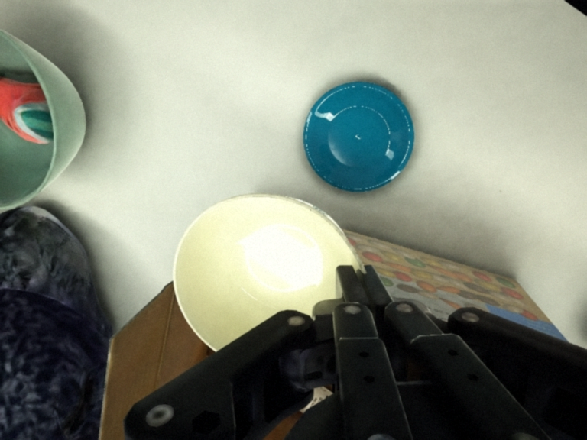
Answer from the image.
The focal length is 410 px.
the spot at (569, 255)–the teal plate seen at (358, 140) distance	22.2 cm
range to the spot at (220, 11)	36.9 cm
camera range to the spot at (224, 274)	20.1 cm
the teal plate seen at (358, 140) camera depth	37.4 cm
